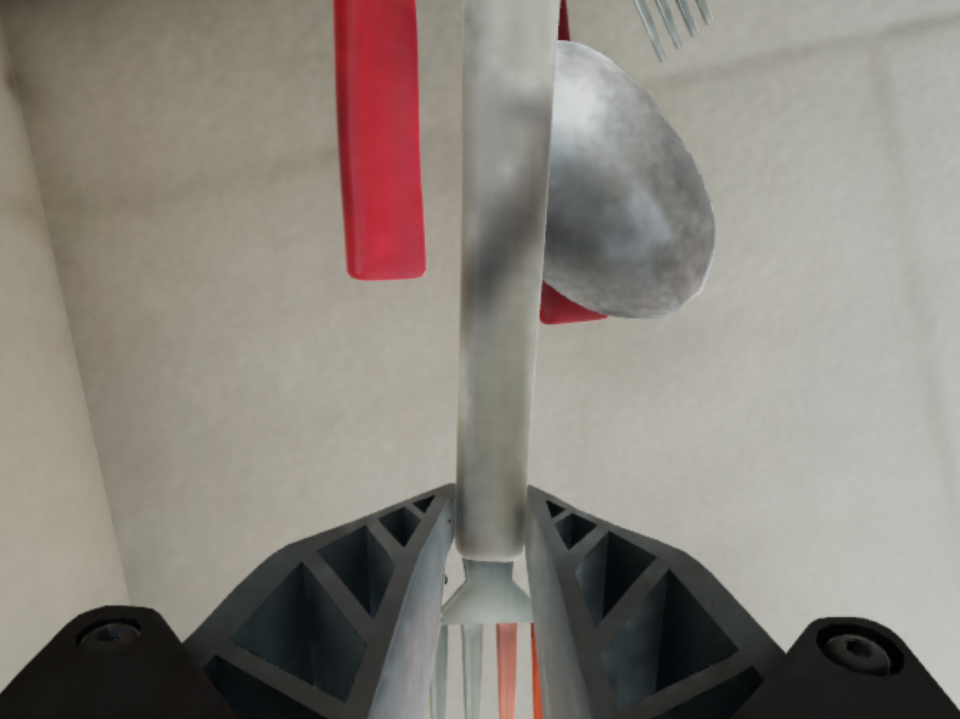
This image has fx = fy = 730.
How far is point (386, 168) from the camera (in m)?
0.14
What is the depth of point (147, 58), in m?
0.27
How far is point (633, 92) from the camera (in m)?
0.13
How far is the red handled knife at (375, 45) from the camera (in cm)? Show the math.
Real span ≈ 1.6 cm
Edges: (334, 47), (417, 44)
Span in the image = sqrt((417 - 334)^2 + (47 - 44)^2) = 83 px
Distance from the camera = focal length * real span / span in the image = 730 * 1.6 / 83 = 14.1 cm
